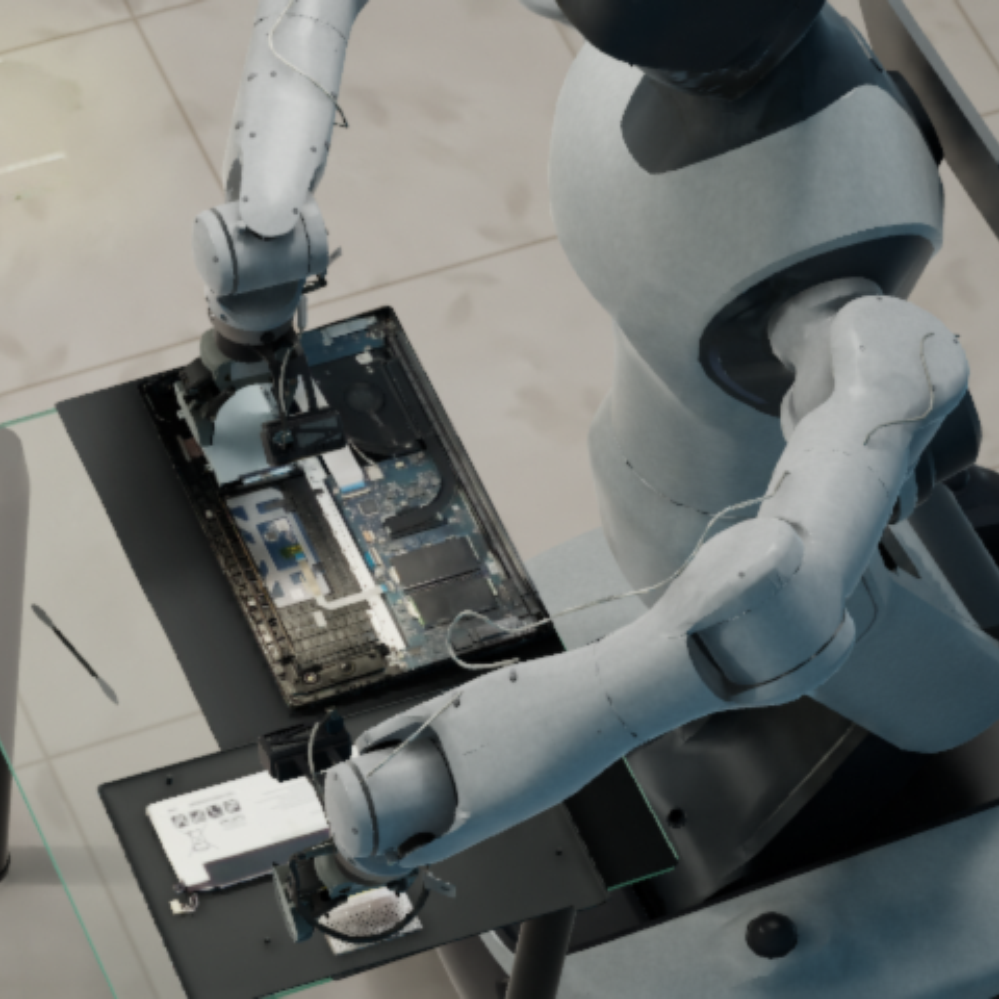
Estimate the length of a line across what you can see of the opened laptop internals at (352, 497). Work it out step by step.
Physical span ≈ 24.9 cm
Edges: (218, 561), (463, 445)
Span in the image = √((463 - 218)² + (561 - 445)²) = 271 px
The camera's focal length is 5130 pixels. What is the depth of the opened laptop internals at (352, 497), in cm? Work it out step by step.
Depth = focal length × physical span / span in the image = 5130 × 24.9 / 271 = 471.4 cm
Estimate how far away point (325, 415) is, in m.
4.360
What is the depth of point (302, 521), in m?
4.457
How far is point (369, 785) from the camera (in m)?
3.802
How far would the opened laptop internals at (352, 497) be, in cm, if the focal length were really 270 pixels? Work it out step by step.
Depth = focal length × physical span / span in the image = 270 × 24.9 / 271 = 24.8 cm
